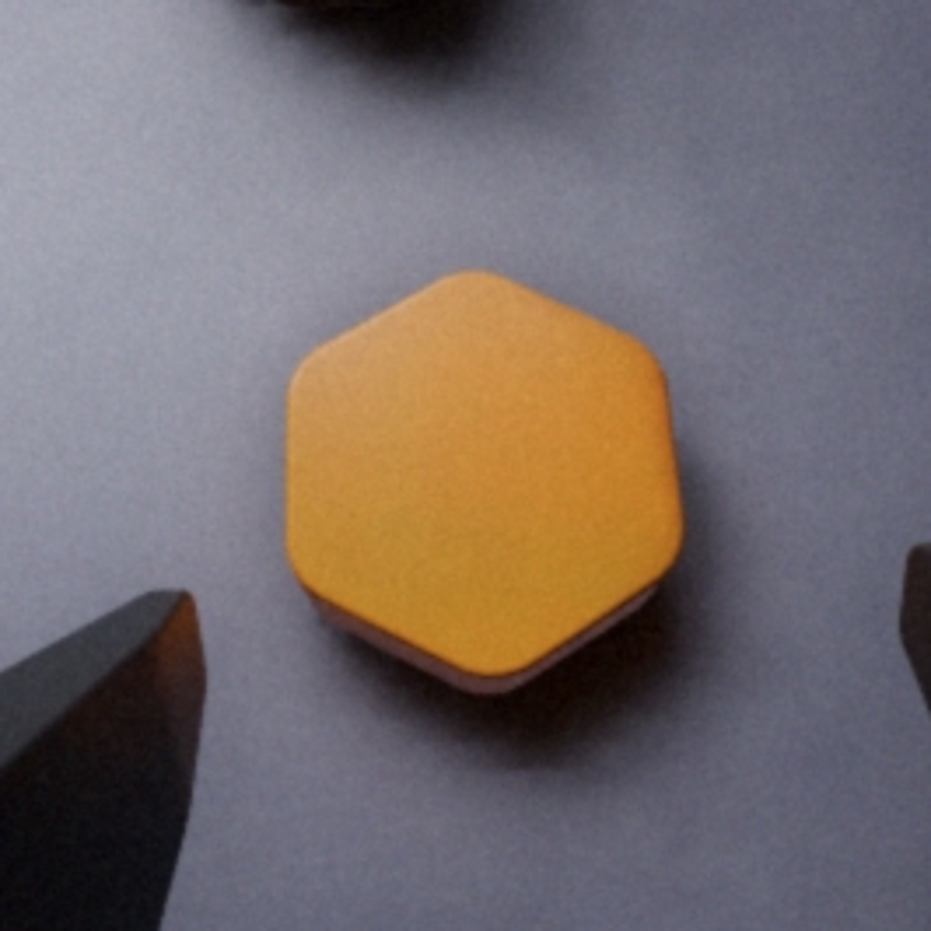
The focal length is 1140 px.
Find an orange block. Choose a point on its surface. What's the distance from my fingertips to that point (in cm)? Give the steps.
Where the fingertips would meet: at (561, 628), depth ≈ 10.4 cm
Orange block: at (495, 547), depth ≈ 13.1 cm
Forward = object depth - fingertip depth = 13.1 - 10.4 = 2.7 cm
Right of the fingertips ≈ -0.6 cm
Down from the fingertips ≈ -0.3 cm
Straight-line distance = √(forward² + right² + down²) = √(2.7² + (-0.6)² + (-0.3)²) = 2.8 cm
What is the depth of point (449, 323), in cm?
14.2
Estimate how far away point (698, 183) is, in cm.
17.2
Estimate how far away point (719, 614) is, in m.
0.144
